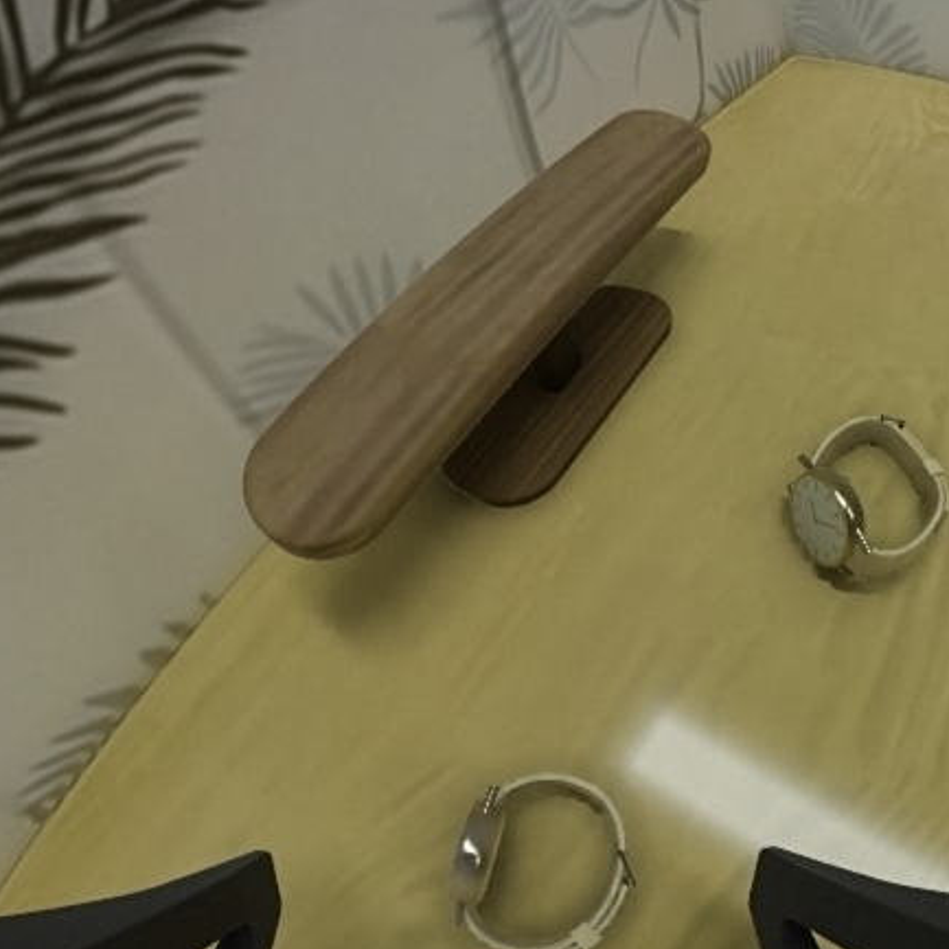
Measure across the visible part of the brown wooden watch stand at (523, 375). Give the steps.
Real span ≈ 8.9 cm
Opposite edges: (425, 271), (587, 443)
Span in the image = sqrt((587 - 425)^2 + (443 - 271)^2) = 236 px
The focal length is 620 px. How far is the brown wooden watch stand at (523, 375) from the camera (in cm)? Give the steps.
Distance from the camera = focal length * real span / span in the image = 620 * 8.9 / 236 = 23.4 cm
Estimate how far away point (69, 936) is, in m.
0.04
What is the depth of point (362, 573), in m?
0.24
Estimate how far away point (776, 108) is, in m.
0.37
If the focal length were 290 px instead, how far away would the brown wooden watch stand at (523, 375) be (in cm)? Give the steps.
Distance from the camera = focal length * real span / span in the image = 290 * 8.9 / 236 = 10.9 cm
